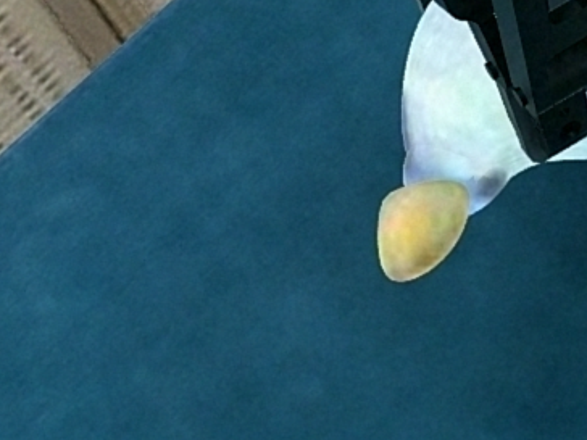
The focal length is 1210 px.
What's the range from the camera to the surface at (536, 37)? No need to be exact. Answer: Looks like 27 centimeters.
What's the range from the camera to the surface at (513, 44)? No need to be exact. Answer: Looks like 27 centimeters.
What's the range from the camera to the surface at (428, 49)? No need to be exact. Answer: Looks like 35 centimeters.
What's the range from the camera to the surface at (415, 132)? No need to be exact. Answer: Looks like 36 centimeters.
What's the range from the camera to the surface at (471, 26)? No need to be exact. Answer: Looks like 31 centimeters.
